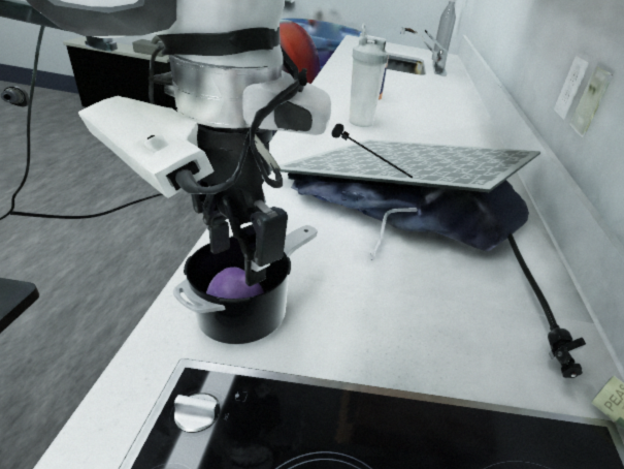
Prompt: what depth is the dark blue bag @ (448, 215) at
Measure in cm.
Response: 62.9 cm

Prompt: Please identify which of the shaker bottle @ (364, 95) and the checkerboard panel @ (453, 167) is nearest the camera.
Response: the checkerboard panel

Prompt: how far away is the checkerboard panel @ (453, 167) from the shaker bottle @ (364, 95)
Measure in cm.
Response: 41.3 cm

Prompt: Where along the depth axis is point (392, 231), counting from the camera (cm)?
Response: 70.4 cm

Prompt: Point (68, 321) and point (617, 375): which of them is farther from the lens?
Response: point (68, 321)

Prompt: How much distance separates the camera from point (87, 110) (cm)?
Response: 36.3 cm

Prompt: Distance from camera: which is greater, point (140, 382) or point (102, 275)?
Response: point (102, 275)

